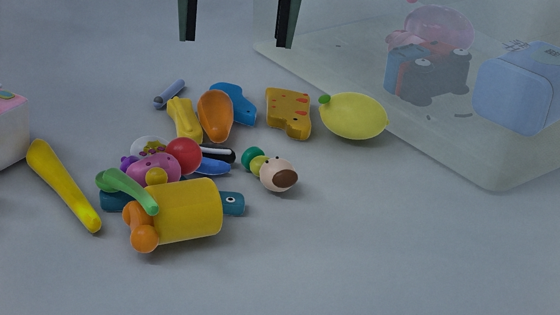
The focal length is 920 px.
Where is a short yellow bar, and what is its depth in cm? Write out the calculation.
Location: (179, 109)
Opposite edges: (175, 124), (196, 117)
Apparent size = √((196 - 175)² + (124 - 117)²) = 22 px
True size ≈ 1.9 cm
Distance = focal length · true size / apparent size = 920 · 1.9 / 22 = 79.5 cm
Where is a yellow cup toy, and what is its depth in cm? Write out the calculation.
Location: (180, 210)
Opposite edges: (122, 217), (218, 191)
Apparent size = √((218 - 122)² + (217 - 191)²) = 99 px
True size ≈ 7.0 cm
Distance = focal length · true size / apparent size = 920 · 7.0 / 99 = 65.1 cm
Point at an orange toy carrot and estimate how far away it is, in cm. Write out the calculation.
Location: (209, 105)
Opposite edges: (198, 117), (233, 114)
Apparent size = √((233 - 198)² + (117 - 114)²) = 35 px
True size ≈ 3.0 cm
Distance = focal length · true size / apparent size = 920 · 3.0 / 35 = 78.9 cm
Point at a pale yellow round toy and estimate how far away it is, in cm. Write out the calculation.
Location: (360, 124)
Opposite edges: (320, 115), (387, 115)
Apparent size = 387 - 320 = 67 px
True size ≈ 5.8 cm
Distance = focal length · true size / apparent size = 920 · 5.8 / 67 = 79.6 cm
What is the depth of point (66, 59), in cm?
89.0
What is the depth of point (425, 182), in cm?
76.5
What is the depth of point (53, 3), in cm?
101.0
